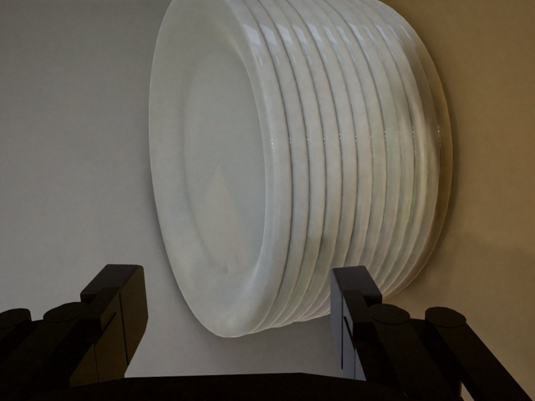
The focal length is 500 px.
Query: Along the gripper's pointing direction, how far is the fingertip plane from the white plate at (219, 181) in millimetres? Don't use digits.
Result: One hundred eighty-one millimetres
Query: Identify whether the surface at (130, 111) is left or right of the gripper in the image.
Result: Left
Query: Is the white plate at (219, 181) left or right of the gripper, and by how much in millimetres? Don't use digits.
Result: Left: twenty-two millimetres
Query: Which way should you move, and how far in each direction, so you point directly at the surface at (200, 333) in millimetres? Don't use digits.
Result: Left: thirty-nine millimetres, down: one hundred twenty millimetres
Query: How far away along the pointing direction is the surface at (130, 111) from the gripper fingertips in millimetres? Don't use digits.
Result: Three hundred twenty-two millimetres
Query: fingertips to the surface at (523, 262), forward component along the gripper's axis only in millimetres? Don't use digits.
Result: One hundred twelve millimetres
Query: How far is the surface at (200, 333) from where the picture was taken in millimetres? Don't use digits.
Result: Three hundred forty-seven millimetres
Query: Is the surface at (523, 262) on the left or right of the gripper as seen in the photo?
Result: Right
